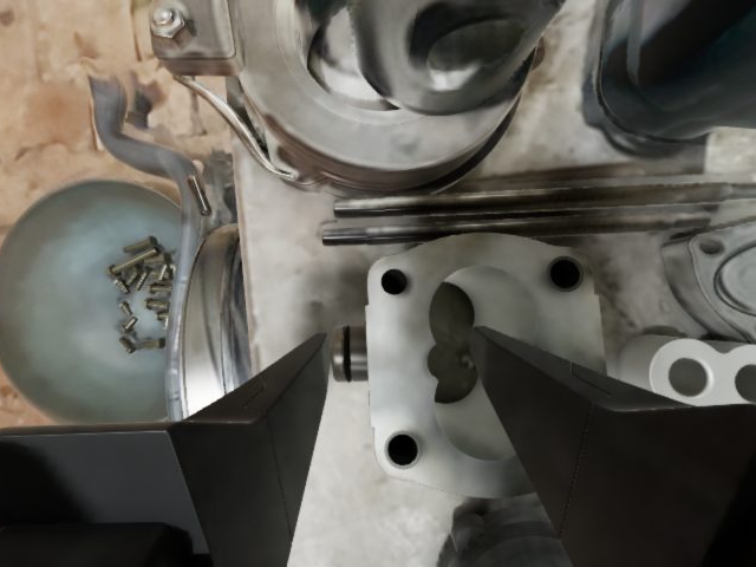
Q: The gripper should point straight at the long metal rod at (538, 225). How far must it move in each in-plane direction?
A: Right 9.0 centimetres, then up 3.1 centimetres.
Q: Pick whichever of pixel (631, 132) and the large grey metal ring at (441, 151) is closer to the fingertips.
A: The large grey metal ring at (441, 151).
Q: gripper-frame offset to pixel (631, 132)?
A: Right 15.9 centimetres, then up 8.5 centimetres, then forward 12.2 centimetres.
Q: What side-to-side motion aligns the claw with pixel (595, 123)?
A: Right 13.7 centimetres.
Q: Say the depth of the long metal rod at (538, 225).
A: 17.8 centimetres.
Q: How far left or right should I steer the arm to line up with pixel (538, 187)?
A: Right 9.8 centimetres.
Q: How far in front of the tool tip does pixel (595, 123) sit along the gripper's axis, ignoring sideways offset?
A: 12.5 centimetres.
